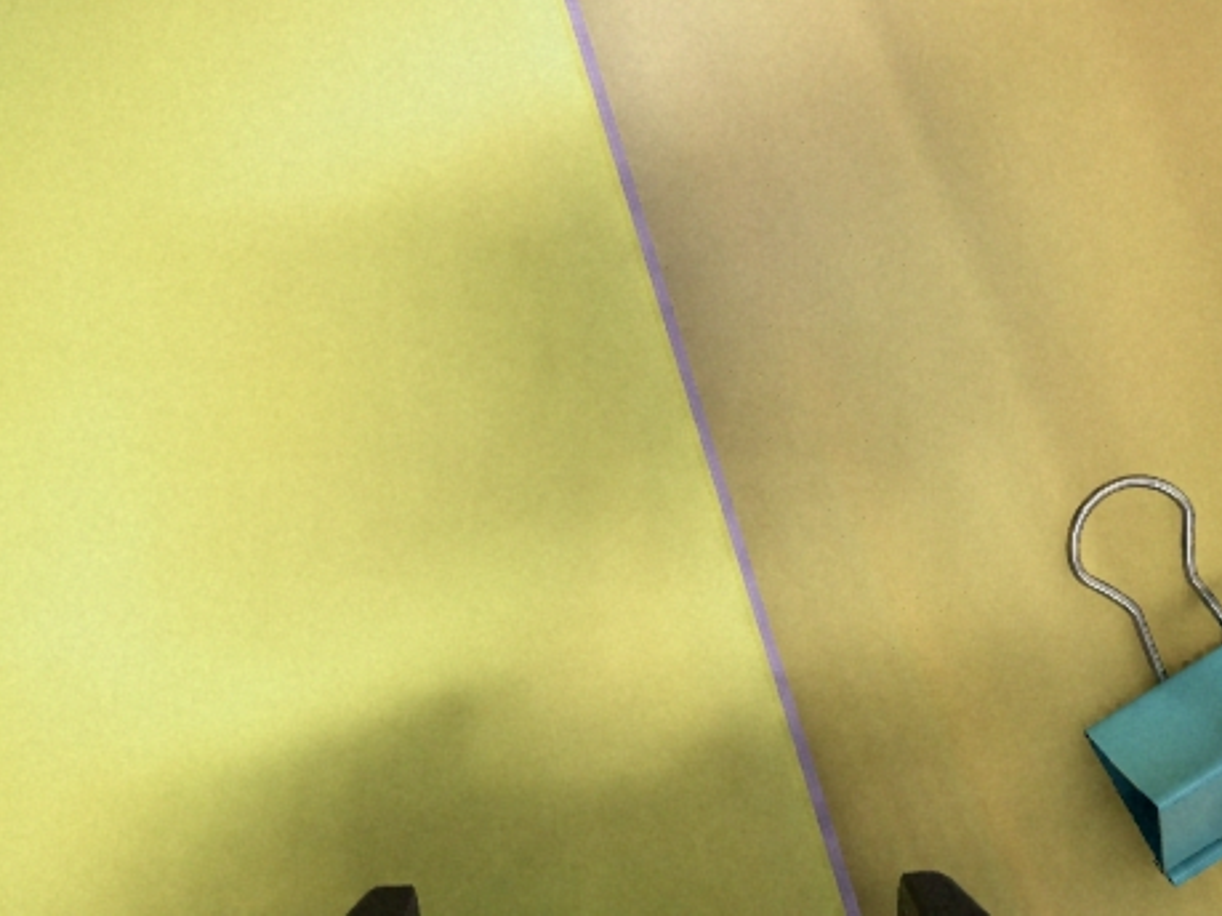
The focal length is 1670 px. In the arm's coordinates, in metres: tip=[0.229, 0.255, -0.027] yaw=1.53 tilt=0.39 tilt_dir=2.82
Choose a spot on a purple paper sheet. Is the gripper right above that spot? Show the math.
Purple paper sheet: pixel (637, 219)
Where the gripper would land: (578, 710)
Offset right in the picture ~ 0.009 m
Offset up in the picture ~ 0.053 m
Picture right, in the arm's axes = (cos(yaw), sin(yaw)) = (cos(1.53), sin(1.53)) = (0.041, 0.999)
Picture up, in the arm's axes = (-sin(yaw), cos(yaw)) = (-0.999, 0.041)
Move = offset right * picture right + offset up * picture up = 0.009 * (0.041, 0.999) + 0.053 * (-0.999, 0.041) = (-0.053, 0.011) m
Goal = tip + move = (0.229, 0.255) + (-0.053, 0.011) = (0.176, 0.266) m
Length of the move = sqrt((-0.053)**2 + 0.011**2) = 0.054 m
Lined up (within 0.02 m)? 0.054 >= 0.02, so no
